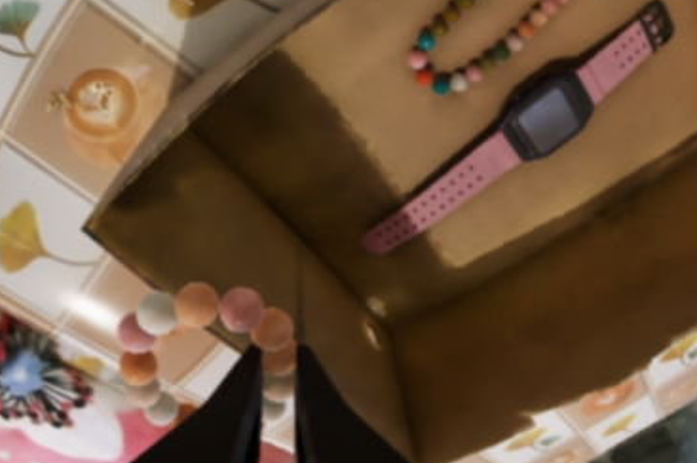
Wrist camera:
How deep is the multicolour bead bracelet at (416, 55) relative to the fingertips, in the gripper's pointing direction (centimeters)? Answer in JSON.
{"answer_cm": 14.9}
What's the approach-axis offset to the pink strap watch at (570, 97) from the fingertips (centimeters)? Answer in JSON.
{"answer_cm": 14.4}
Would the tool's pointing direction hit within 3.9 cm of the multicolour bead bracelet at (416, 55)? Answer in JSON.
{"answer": false}
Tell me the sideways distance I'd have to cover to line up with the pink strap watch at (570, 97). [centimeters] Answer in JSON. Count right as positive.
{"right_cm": 15.1}
